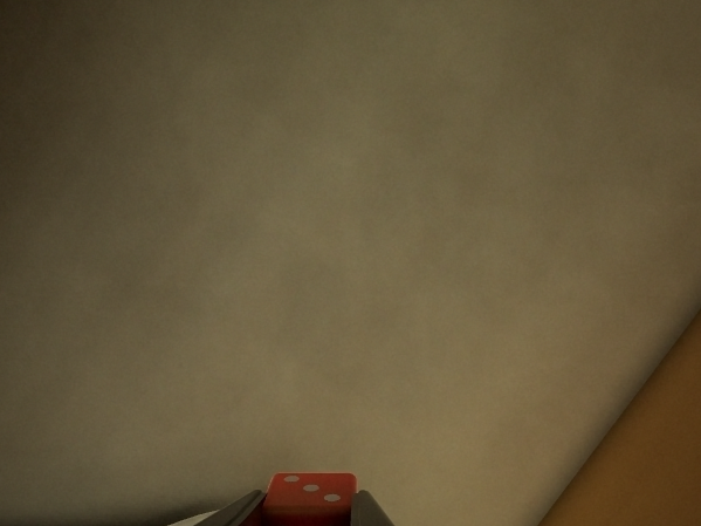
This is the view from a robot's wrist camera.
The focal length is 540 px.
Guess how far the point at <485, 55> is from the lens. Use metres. ~0.217 m
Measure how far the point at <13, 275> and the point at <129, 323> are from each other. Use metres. ~0.050 m
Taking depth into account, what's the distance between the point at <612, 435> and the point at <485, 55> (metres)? ~0.165 m
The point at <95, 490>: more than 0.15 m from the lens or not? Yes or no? yes
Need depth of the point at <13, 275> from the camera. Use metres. ~0.224 m
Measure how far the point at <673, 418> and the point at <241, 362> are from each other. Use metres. ~0.170 m
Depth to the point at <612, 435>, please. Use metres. ~0.226 m
